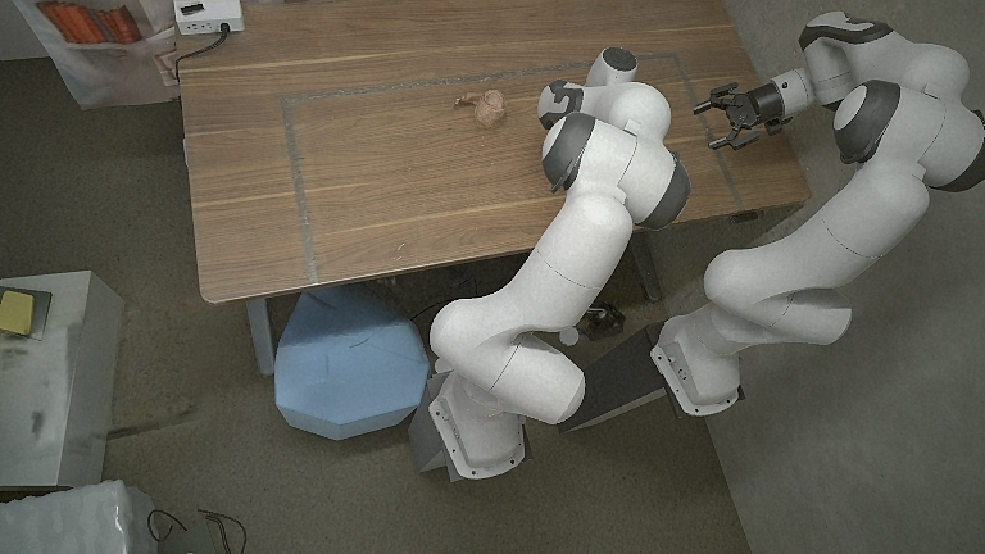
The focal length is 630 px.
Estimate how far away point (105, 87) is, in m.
1.564
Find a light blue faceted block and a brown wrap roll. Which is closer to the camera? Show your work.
Light blue faceted block: pixel (326, 344), depth: about 169.4 cm
Brown wrap roll: pixel (488, 117), depth: about 147.4 cm
Compare the depths: 147.4 < 169.4
Closer: brown wrap roll
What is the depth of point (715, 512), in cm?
216.8
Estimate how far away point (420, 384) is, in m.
1.702
